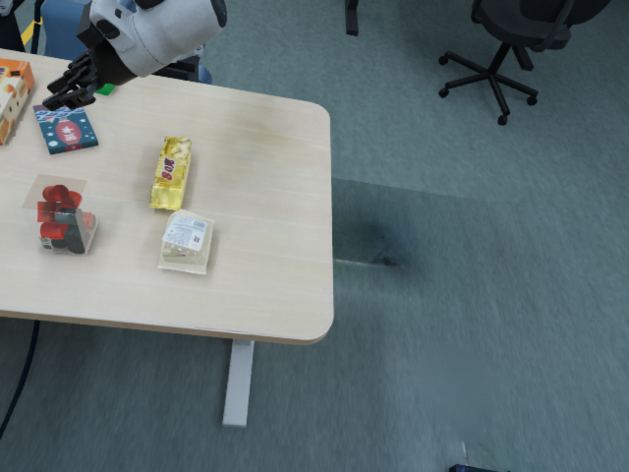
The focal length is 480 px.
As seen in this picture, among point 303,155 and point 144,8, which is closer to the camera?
point 144,8

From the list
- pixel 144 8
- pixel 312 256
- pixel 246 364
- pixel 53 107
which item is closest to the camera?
pixel 144 8

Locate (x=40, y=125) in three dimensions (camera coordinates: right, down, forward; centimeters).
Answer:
(-58.2, -23.5, 102.2)

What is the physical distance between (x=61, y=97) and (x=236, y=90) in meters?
0.54

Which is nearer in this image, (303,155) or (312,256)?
(312,256)

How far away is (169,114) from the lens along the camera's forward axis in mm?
1150

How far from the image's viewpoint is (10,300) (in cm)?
79.2

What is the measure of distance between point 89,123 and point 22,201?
236 millimetres

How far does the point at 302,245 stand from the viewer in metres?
0.98

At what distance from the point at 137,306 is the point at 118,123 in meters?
0.48

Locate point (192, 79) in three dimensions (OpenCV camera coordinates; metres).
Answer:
(-0.341, -0.436, 1.337)

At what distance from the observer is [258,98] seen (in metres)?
1.26

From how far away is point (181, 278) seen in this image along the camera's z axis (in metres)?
0.88

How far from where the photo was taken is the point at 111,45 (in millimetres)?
754

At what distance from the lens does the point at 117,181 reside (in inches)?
39.05

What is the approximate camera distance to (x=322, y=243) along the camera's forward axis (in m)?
1.00

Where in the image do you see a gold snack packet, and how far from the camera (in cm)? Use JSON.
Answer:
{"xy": [163, 190], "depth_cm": 94.2}

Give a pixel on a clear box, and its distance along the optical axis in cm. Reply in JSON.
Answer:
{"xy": [68, 206], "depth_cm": 79.2}

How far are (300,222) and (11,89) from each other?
0.67m
